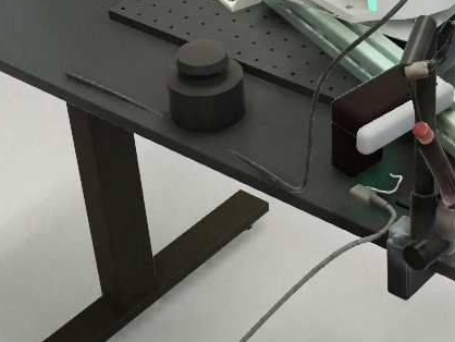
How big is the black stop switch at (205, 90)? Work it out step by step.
Actual size ≈ 9.6 cm
Endpoints: (199, 39), (211, 131)
Size in pixels = √((211 − 199)² + (131 − 39)²) = 93 px
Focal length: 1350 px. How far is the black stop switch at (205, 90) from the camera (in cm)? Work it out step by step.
Depth = focal length × actual size ÷ size in pixels = 1350 × 9.6 ÷ 93 = 139.4 cm
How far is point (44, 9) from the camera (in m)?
1.61
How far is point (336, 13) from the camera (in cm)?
144.8
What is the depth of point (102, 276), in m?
2.16
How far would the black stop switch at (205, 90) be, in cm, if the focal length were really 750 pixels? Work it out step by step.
Depth = focal length × actual size ÷ size in pixels = 750 × 9.6 ÷ 93 = 77.4 cm
